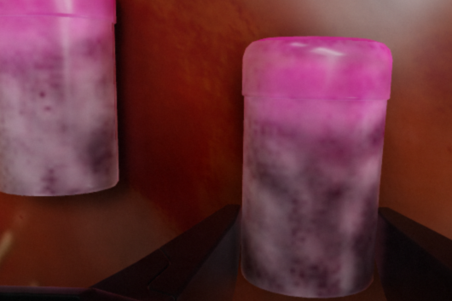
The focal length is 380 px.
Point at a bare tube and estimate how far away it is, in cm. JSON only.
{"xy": [325, 149], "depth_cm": 8.7}
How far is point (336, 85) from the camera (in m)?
0.085
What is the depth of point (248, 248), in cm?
9.6
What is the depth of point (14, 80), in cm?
10.0
